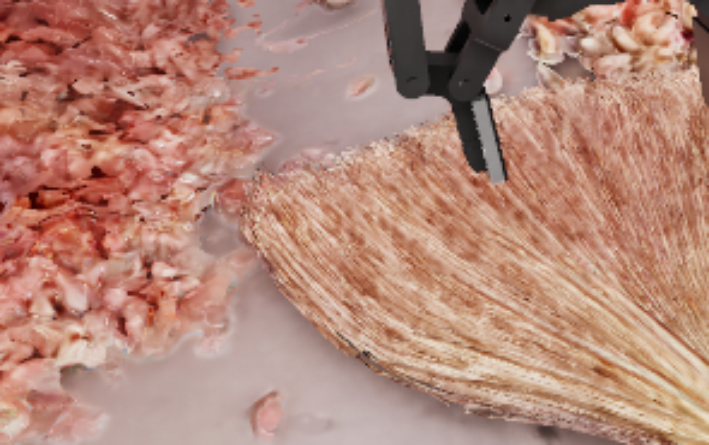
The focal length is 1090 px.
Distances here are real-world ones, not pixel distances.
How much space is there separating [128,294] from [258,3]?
245mm

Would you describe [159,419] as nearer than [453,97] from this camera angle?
No

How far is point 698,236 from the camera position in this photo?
0.51 metres

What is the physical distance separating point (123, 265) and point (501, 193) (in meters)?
0.21

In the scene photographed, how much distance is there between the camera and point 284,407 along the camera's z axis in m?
0.54

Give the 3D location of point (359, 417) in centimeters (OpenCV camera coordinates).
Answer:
(0.3, 9.2, 53.2)

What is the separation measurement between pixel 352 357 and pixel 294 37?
0.840ft

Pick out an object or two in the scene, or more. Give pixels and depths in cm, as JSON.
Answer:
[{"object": "straw broom", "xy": [654, 205], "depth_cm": 52.5}]

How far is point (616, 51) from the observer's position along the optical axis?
652 millimetres

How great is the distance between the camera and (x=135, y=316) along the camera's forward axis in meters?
0.58

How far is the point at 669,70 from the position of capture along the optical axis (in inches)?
24.67

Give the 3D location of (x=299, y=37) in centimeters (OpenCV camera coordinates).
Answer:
(-3.6, -12.2, 72.3)

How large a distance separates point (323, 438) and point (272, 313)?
80 millimetres

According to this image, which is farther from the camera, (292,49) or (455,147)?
(292,49)

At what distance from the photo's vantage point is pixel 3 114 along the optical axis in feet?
2.19

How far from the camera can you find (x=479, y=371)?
499mm

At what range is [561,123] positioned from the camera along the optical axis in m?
0.56
